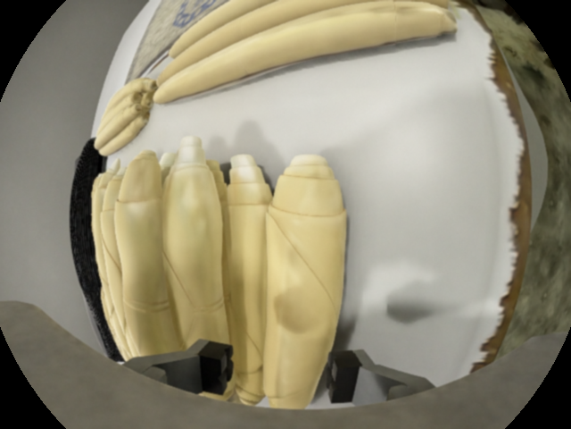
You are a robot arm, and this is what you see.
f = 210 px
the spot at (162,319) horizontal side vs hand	left
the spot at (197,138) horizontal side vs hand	left
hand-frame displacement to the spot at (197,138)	left 5.0 centimetres, up 11.3 centimetres, forward 1.7 centimetres
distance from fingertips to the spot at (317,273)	4.3 centimetres
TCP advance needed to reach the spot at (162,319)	1.3 centimetres
